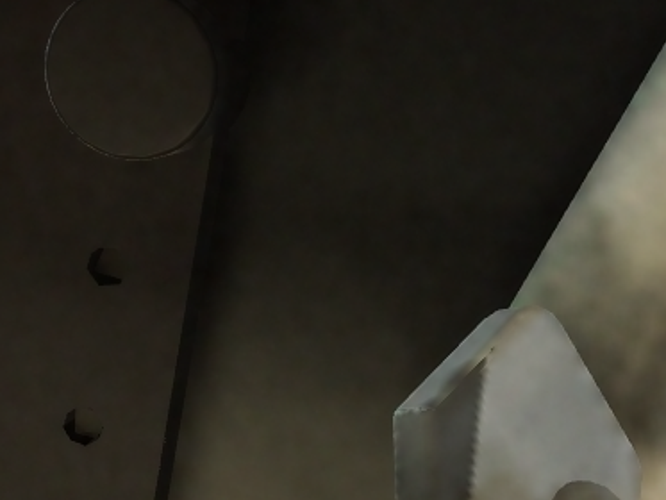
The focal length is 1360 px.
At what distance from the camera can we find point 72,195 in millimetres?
211

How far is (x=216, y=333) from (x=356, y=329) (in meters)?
0.02

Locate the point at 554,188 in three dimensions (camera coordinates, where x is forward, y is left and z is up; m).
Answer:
(0.211, -0.035, 0.010)

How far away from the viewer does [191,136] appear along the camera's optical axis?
0.637 feet

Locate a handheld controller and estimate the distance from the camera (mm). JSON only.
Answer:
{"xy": [595, 479], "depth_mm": 165}

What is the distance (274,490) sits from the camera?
224mm

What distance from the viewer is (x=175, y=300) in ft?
0.69

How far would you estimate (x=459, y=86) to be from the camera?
21.1cm

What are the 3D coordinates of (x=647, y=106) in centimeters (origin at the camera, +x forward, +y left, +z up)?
(18.6, -4.3, 2.0)

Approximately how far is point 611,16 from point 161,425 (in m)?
0.09

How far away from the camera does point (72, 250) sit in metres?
0.21

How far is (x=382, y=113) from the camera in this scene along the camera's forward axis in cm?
21.3

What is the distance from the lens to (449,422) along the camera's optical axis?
151mm
